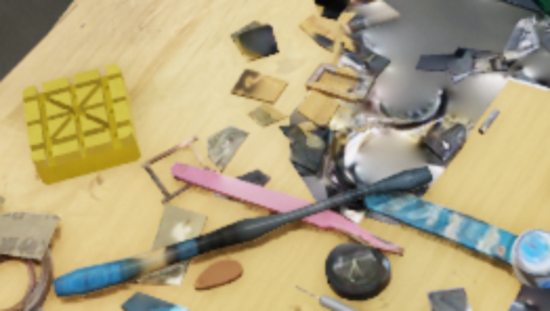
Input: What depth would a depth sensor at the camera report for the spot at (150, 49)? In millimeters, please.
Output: 900
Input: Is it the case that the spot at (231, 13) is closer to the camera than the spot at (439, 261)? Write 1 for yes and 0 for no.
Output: 0
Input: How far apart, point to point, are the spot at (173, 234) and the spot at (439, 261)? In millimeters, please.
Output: 147
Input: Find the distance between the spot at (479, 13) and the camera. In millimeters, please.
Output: 871
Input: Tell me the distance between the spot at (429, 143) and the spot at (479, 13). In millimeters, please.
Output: 105
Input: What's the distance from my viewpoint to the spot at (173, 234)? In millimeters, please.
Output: 806
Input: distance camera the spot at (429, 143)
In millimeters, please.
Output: 811
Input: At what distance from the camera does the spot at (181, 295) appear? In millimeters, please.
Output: 783
